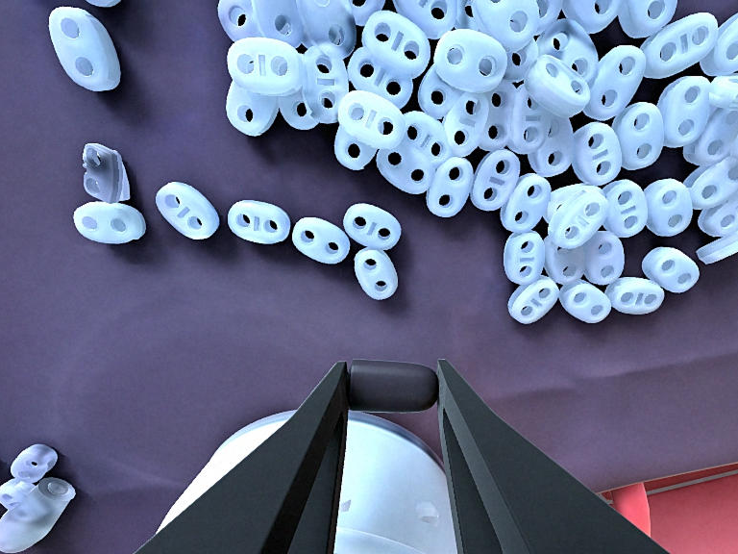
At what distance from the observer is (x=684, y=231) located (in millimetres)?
127

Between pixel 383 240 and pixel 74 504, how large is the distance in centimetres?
23.4

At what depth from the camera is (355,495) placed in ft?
0.409

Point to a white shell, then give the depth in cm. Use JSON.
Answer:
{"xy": [651, 131], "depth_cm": 10.8}

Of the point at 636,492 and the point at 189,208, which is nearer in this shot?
the point at 189,208

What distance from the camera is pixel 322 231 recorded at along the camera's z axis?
0.130 m

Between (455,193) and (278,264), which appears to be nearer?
(455,193)

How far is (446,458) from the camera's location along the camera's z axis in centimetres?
9.4

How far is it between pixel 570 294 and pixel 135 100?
0.587ft

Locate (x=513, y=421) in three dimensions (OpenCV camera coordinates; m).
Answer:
(0.076, 0.075, 0.167)

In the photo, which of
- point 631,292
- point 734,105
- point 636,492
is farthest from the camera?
point 636,492

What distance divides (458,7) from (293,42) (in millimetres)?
52

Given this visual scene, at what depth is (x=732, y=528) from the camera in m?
0.396

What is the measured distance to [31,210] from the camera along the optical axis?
0.144 meters

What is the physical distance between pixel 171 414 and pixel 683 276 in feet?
0.806

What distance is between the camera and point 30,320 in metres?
0.162

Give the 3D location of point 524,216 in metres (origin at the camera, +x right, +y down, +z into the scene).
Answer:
(0.062, -0.024, 0.128)

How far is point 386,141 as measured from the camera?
0.358 ft
